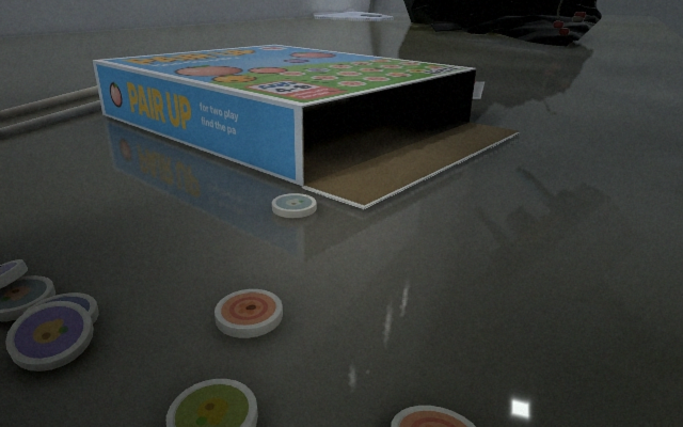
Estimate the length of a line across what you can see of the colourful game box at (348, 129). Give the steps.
True size ≈ 23.6 cm
Opposite edges: (100, 100), (492, 147)
Apparent size = √((492 − 100)² + (147 − 100)²) = 395 px
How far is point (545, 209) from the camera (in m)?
0.191
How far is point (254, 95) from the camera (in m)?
0.206
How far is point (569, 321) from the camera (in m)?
0.126
